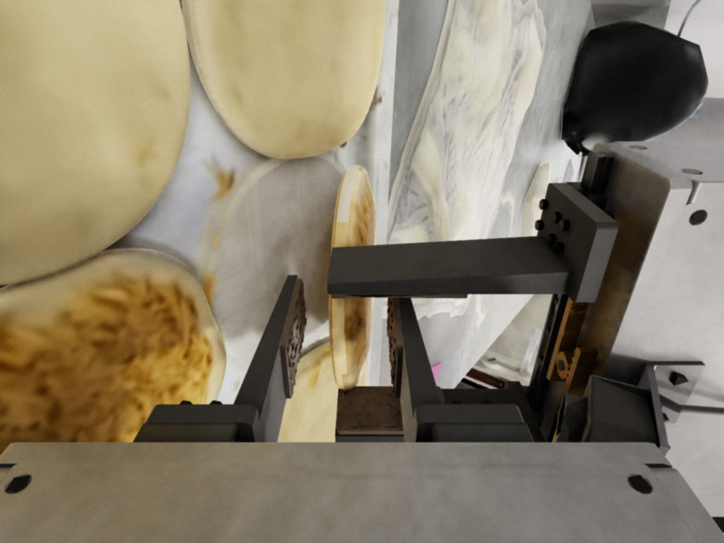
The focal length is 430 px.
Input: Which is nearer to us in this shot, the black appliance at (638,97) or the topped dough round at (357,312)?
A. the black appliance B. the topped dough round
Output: B. the topped dough round
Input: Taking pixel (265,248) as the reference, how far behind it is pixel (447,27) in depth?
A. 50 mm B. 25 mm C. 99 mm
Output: C. 99 mm
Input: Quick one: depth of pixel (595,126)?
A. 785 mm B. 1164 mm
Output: A. 785 mm
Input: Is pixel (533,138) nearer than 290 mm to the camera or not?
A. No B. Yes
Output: A. No
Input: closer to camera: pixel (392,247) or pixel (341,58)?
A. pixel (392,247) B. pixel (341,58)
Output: A. pixel (392,247)
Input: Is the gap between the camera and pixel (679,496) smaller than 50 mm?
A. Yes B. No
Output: B. No
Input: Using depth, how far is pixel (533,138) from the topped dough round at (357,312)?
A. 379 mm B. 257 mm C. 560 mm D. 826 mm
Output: C. 560 mm
